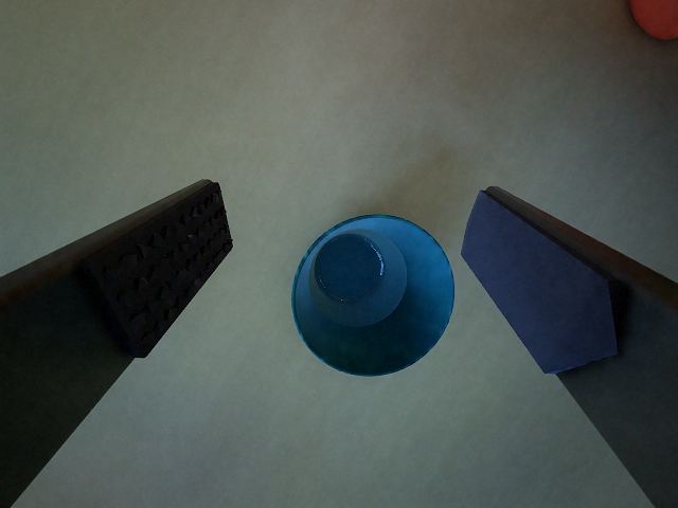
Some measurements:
Prompt: What's the depth to the surface at [648, 169]?
(A) 0.22 m
(B) 0.43 m
Response: A

Prompt: What's the depth to the teal plastic cup seen at [393, 268]?
(A) 0.09 m
(B) 0.16 m
Response: B

Prompt: What's the depth to the surface at [97, 406]?
(A) 0.37 m
(B) 0.71 m
(C) 0.19 m
(D) 0.10 m
Response: C

Prompt: What's the depth to the surface at [541, 348]?
(A) 0.03 m
(B) 0.05 m
(C) 0.11 m
(D) 0.01 m
Response: B

